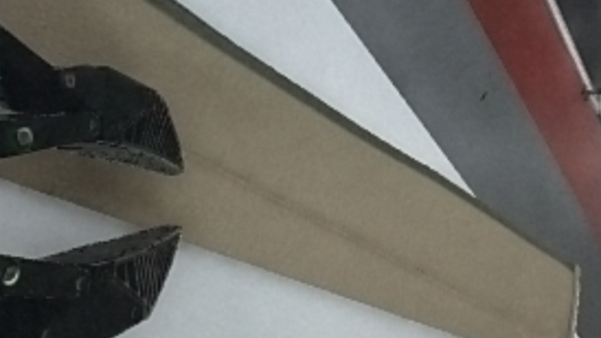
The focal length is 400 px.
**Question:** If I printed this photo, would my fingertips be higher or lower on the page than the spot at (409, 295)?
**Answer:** Higher.

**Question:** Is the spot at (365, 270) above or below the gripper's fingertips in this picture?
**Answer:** Below.

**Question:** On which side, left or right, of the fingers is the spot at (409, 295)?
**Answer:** Right.

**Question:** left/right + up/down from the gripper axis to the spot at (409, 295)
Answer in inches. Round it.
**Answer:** 5 in right, then 3 in down.

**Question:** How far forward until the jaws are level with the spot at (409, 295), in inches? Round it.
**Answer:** 6 in.

